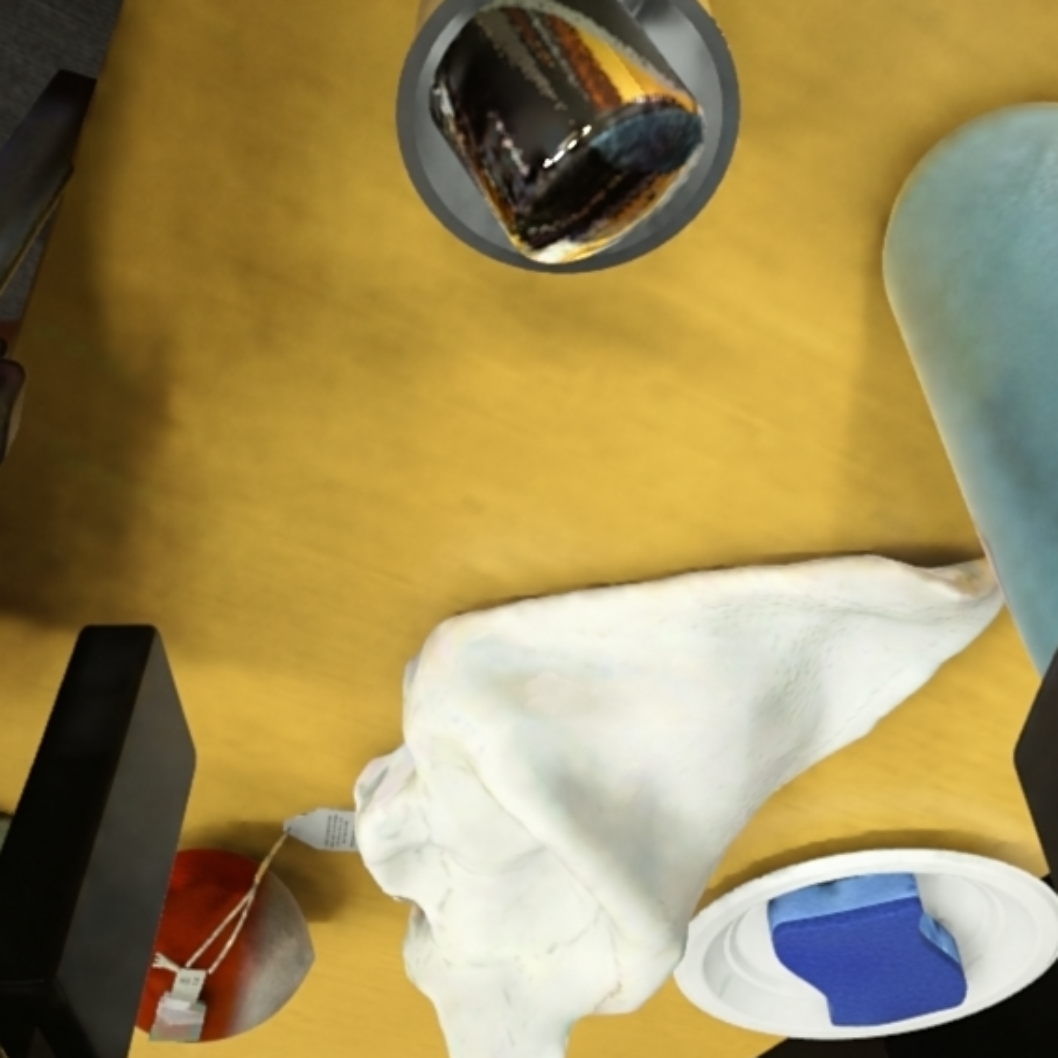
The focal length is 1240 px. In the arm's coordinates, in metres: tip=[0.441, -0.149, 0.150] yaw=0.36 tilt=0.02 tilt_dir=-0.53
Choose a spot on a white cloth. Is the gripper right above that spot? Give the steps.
White cloth: pixel (689, 696)
Going straight down, the gripper lands at: (577, 195)
Error right in the image: about 0.043 m
Error up in the image: about -0.221 m
Image right, in the arm's axes = (cos(yaw), sin(yaw)) = (cos(0.36), sin(0.36)) = (0.936, 0.352)
Image up, in the arm's axes = (-sin(yaw), cos(yaw)) = (-0.352, 0.936)
Move = error right * image right + error up * image up = 0.043 * (0.936, 0.352) + (-0.221) * (-0.352, 0.936) = (0.118, -0.192) m
Goal = tip + move = (0.441, -0.149) + (0.118, -0.192) = (0.559, -0.341) m
Length of the move = sqrt(0.118^2 + (-0.192)^2) = 0.225 m
Lined up (within 0.02 m)? 0.225 >= 0.02, so no
